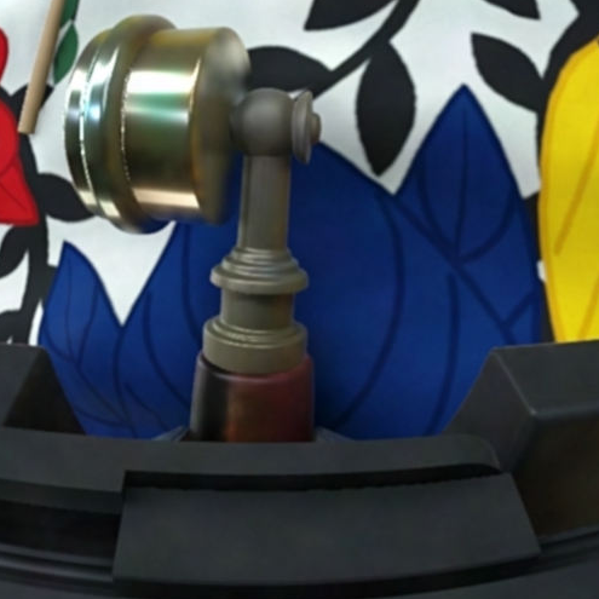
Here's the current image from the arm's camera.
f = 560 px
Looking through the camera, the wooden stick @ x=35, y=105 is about 8.4 in away.
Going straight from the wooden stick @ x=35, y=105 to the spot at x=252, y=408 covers 6.5 in.
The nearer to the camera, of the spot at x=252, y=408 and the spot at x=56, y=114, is the spot at x=252, y=408.
